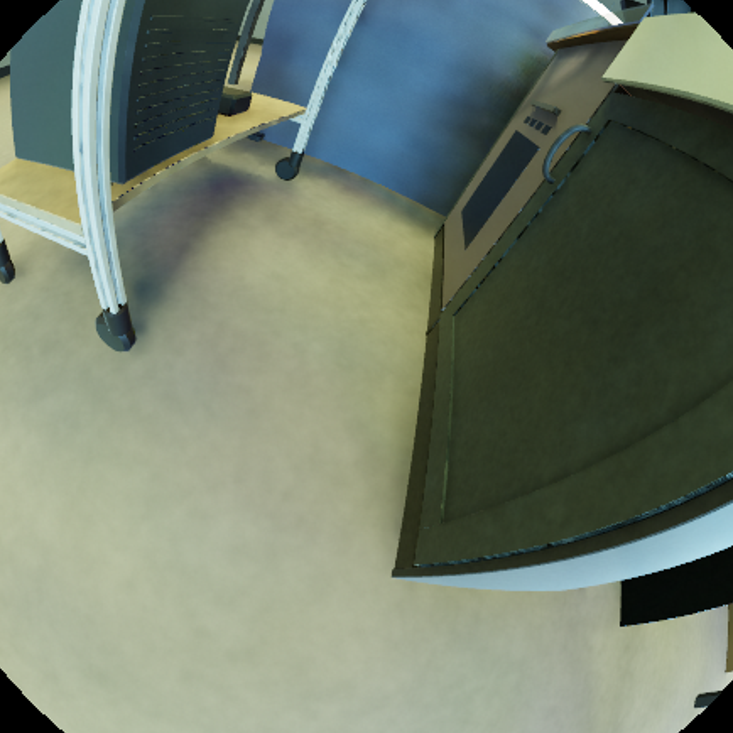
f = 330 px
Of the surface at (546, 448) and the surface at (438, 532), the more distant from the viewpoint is the surface at (438, 532).
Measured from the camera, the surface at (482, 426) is 10 inches away.
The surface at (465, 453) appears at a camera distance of 11 inches.
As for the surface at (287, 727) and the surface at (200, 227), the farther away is the surface at (200, 227).
